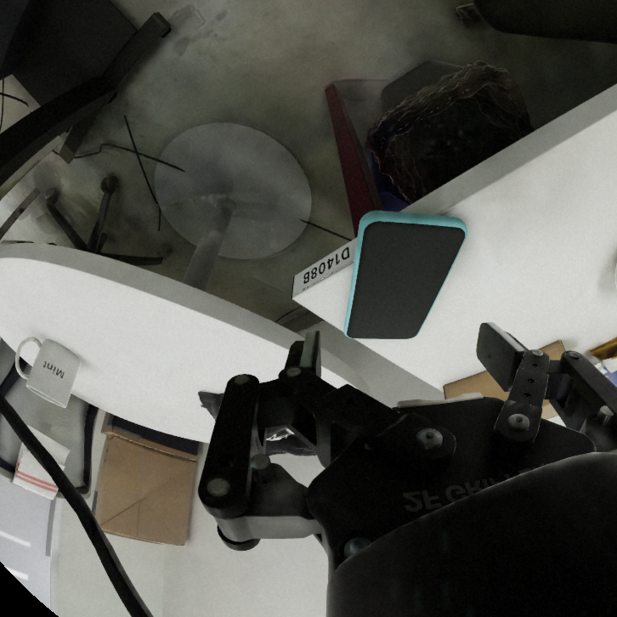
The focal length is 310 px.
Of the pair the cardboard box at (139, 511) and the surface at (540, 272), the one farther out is the cardboard box at (139, 511).
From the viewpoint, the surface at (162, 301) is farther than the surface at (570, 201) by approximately twelve centimetres.
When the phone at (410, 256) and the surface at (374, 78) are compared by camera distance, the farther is the surface at (374, 78).
